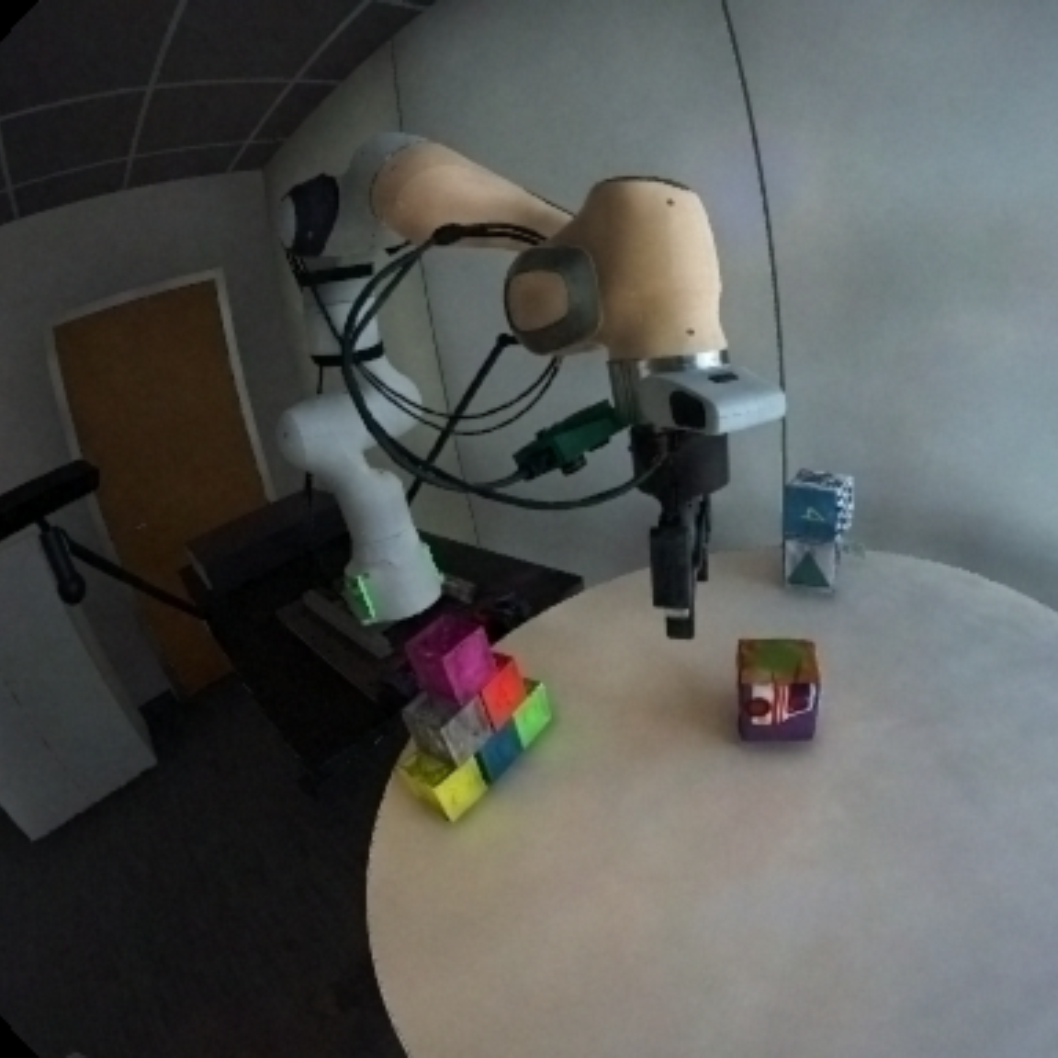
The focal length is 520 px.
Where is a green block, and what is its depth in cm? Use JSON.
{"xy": [530, 723], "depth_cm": 52.6}
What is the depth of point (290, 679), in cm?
77.9
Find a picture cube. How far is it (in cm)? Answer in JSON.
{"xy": [794, 692], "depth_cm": 43.3}
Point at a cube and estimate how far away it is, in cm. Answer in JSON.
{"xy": [816, 560], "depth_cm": 67.4}
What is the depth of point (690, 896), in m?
0.336
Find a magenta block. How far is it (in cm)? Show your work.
Pixel: (461, 670)
Edge pixels: (428, 625), (477, 691)
Size in pixels = √((477 − 428)² + (691 − 625)²) = 82 px
True size ≈ 7.5 cm
Distance = focal length × true size / size in pixels = 520 × 7.5 / 82 = 47.6 cm
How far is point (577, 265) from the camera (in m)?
0.323
